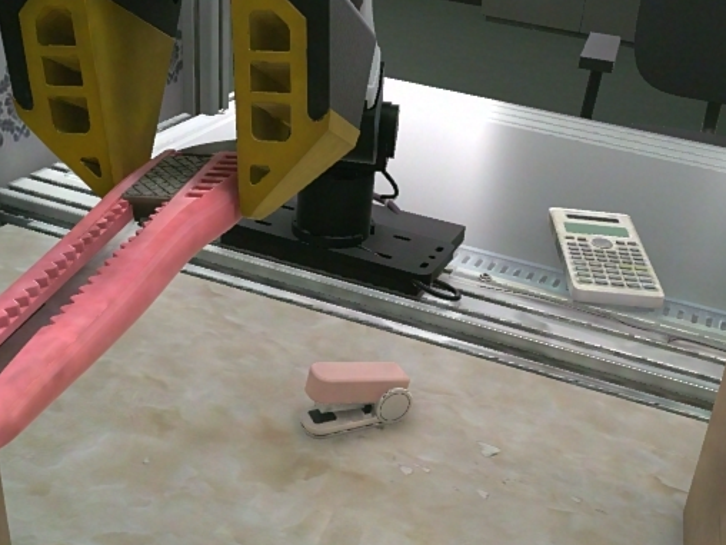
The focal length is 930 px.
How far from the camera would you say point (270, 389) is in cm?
61.8

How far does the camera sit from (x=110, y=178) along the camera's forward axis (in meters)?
0.263

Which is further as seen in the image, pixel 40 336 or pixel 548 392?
pixel 548 392

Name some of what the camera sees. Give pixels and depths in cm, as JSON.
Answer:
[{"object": "white calculator", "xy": [603, 275], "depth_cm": 77.0}]

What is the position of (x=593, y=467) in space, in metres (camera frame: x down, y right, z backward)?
(0.120, 0.143, -0.566)

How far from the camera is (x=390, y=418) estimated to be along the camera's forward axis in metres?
0.588

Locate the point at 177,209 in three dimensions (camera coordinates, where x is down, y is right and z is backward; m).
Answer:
(-0.016, -0.047, -0.244)

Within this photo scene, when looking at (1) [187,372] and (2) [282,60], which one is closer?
(2) [282,60]

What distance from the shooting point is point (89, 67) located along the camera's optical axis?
25.2cm

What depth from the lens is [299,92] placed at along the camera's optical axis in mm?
242

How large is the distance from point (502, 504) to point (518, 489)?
1.7 centimetres

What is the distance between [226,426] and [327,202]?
9.08 inches

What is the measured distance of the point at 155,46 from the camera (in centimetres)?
28.6

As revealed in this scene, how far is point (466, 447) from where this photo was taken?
0.577 metres

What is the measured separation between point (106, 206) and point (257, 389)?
1.256 feet

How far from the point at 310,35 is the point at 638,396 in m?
0.509

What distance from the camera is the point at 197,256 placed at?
80.3cm

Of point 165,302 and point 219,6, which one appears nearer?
point 165,302
